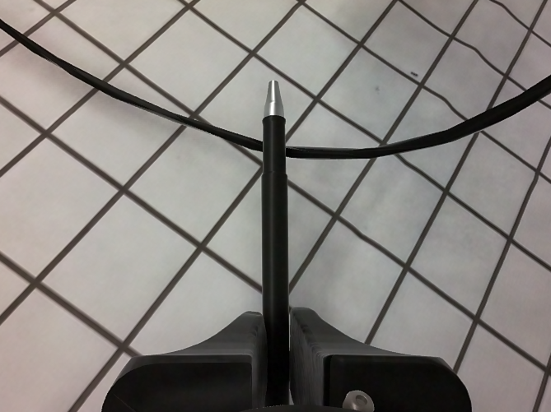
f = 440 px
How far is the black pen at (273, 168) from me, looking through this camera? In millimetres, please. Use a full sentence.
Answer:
In this image, the depth of the black pen at (273, 168) is roughly 151mm.
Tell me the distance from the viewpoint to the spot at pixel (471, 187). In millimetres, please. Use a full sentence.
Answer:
Relative to the camera, the spot at pixel (471, 187) sits at a depth of 223mm.
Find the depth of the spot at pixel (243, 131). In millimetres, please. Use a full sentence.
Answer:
The spot at pixel (243, 131) has a depth from the camera of 200mm.
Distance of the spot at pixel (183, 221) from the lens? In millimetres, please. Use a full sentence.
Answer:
The z-distance from the camera to the spot at pixel (183, 221) is 178mm.
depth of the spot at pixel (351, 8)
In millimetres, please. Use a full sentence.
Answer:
The depth at the spot at pixel (351, 8) is 246mm.
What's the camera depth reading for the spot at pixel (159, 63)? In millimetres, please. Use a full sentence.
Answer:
In this image, the depth of the spot at pixel (159, 63) is roughly 202mm.
